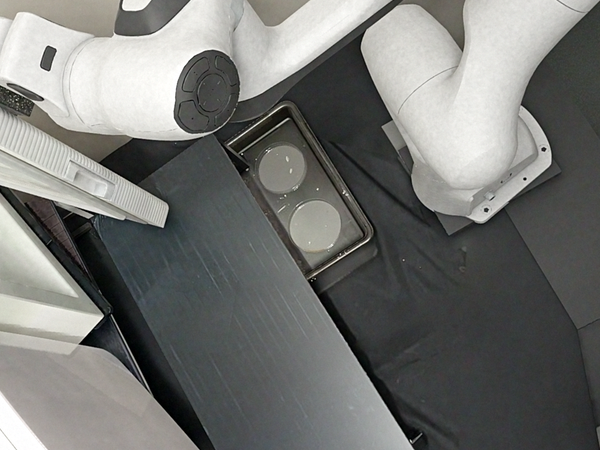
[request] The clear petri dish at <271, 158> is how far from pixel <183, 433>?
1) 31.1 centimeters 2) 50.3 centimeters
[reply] 2) 50.3 centimeters
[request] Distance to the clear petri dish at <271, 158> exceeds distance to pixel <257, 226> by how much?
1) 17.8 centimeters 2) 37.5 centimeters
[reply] 1) 17.8 centimeters
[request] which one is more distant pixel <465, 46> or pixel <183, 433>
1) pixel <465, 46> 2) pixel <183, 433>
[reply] 2) pixel <183, 433>
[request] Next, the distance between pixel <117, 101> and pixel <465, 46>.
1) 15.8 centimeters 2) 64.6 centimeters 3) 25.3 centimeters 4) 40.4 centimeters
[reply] 4) 40.4 centimeters
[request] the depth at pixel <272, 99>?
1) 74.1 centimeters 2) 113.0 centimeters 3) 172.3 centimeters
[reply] 1) 74.1 centimeters
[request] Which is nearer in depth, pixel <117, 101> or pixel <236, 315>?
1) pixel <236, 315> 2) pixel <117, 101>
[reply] 2) pixel <117, 101>
